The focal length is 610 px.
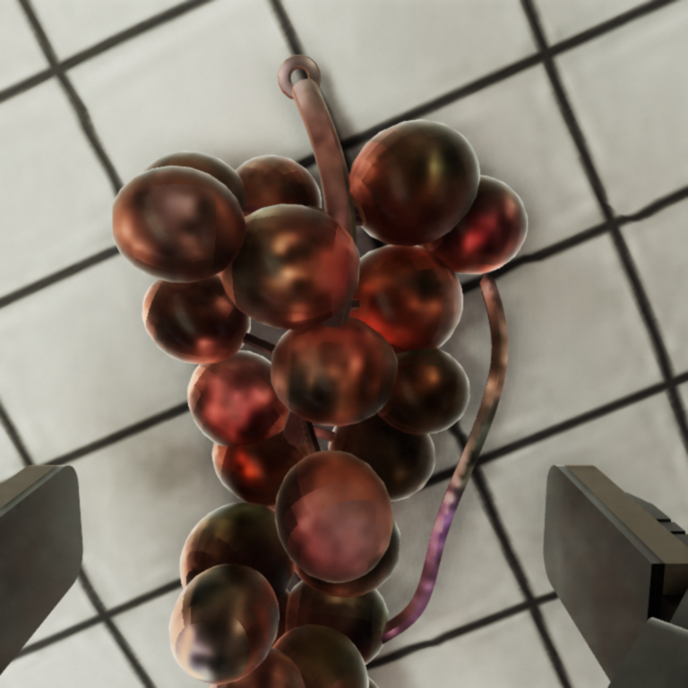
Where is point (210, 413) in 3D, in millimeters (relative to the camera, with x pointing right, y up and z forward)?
(-26, -13, 116)

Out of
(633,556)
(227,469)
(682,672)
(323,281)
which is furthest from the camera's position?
(227,469)

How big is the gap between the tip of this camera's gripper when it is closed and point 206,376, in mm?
32

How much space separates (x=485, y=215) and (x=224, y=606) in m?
0.080

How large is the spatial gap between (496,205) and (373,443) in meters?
0.049

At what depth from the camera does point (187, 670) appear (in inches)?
3.83

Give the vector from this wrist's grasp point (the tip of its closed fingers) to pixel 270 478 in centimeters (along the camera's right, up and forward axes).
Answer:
(-0.8, 0.4, 0.1)

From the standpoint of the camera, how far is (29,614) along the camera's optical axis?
3.67 inches

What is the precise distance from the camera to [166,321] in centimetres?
10.6

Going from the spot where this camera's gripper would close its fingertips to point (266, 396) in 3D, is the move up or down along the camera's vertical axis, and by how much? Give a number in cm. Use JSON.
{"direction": "up", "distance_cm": 2.0}

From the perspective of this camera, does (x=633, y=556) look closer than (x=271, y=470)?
Yes

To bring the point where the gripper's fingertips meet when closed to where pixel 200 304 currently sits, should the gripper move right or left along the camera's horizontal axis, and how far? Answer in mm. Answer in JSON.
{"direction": "left", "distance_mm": 19}

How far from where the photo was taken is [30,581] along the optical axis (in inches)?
3.69

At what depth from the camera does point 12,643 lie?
0.291 ft

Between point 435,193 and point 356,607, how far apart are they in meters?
0.084

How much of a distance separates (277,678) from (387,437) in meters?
0.046

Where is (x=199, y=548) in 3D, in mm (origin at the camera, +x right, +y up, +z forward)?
(-27, -38, 112)

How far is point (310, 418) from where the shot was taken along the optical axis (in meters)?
0.109

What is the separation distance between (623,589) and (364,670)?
0.192 ft

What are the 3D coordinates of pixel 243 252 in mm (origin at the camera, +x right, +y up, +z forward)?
(-16, 15, 99)

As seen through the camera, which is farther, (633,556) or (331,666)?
(331,666)

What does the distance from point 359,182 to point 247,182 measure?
22 mm

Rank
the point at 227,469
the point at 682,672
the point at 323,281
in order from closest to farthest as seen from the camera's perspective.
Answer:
the point at 682,672 < the point at 323,281 < the point at 227,469

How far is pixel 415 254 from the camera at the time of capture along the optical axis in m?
0.112

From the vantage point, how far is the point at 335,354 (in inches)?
4.07

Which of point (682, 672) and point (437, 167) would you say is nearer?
point (682, 672)

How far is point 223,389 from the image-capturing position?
116mm
